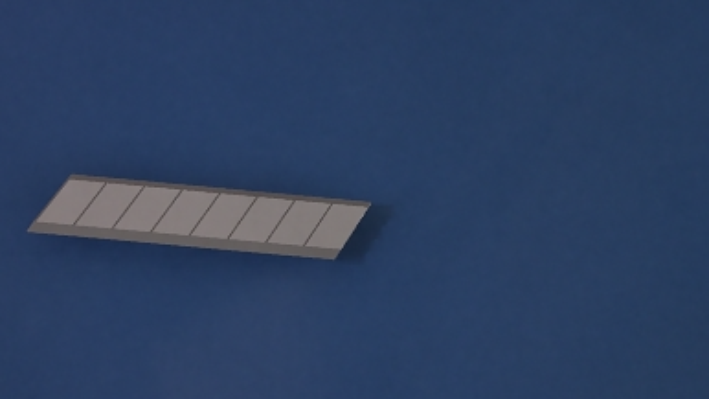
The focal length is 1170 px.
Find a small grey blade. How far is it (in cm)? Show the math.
Position in the image: (118, 199)
Opposite edges: (47, 202), (352, 230)
Apparent size = sqrt((352 - 47)^2 + (230 - 202)^2) = 306 px
Actual size: about 4.0 cm
Distance = focal length * actual size / apparent size = 1170 * 4.0 / 306 = 15.3 cm
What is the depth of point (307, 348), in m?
0.150
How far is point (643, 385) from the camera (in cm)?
15.2
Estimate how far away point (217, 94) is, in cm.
16.5
